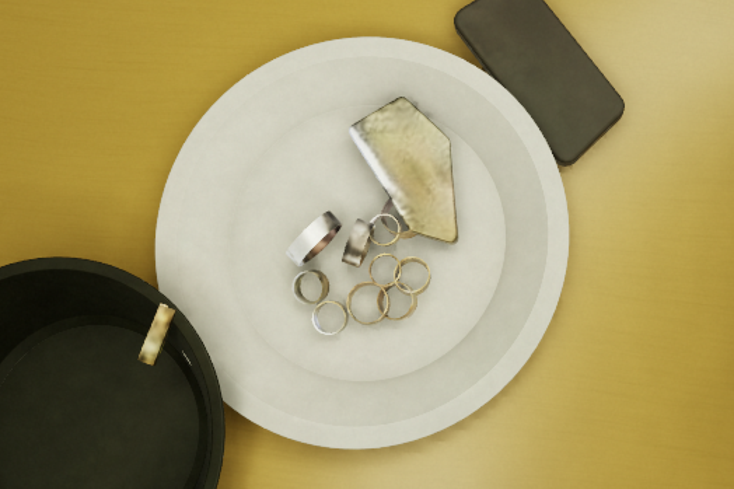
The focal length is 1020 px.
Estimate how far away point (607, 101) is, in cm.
59.1
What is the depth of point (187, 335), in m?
0.523
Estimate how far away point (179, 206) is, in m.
0.576
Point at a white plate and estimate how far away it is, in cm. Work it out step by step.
Location: (335, 289)
Edges: (264, 64), (469, 415)
Apparent size = √((469 − 264)² + (415 − 64)²) = 406 px
True size ≈ 23.0 cm
Distance = focal length × true size / apparent size = 1020 × 23.0 / 406 = 57.8 cm
